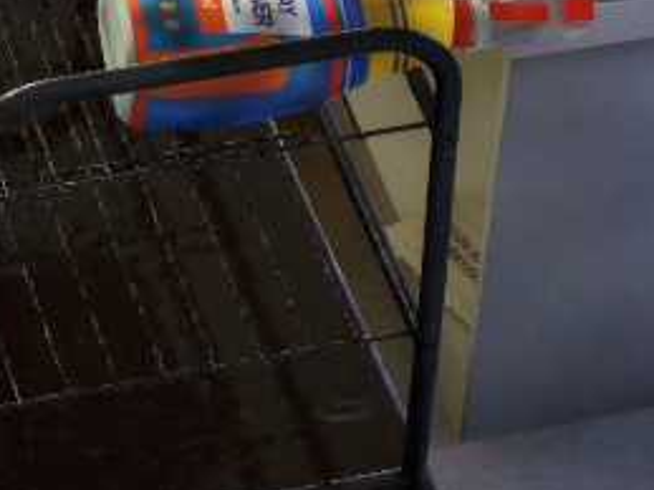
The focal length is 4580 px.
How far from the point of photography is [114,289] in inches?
117.98

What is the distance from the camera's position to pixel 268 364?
2.954 meters

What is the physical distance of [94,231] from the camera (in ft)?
9.954

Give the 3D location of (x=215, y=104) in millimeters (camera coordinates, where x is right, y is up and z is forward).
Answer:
(-63, 80, 2615)

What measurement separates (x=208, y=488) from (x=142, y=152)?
1.008ft

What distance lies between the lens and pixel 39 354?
2951mm

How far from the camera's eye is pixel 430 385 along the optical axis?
279.1 cm

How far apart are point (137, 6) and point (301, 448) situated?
403 mm

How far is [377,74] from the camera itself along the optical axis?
2654mm

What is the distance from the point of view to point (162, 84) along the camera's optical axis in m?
2.546

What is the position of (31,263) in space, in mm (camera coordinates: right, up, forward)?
(-194, -12, 3010)

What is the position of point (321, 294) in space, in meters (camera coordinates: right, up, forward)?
(-0.003, -0.032, 3.002)

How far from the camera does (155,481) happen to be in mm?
2878

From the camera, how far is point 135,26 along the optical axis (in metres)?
2.604
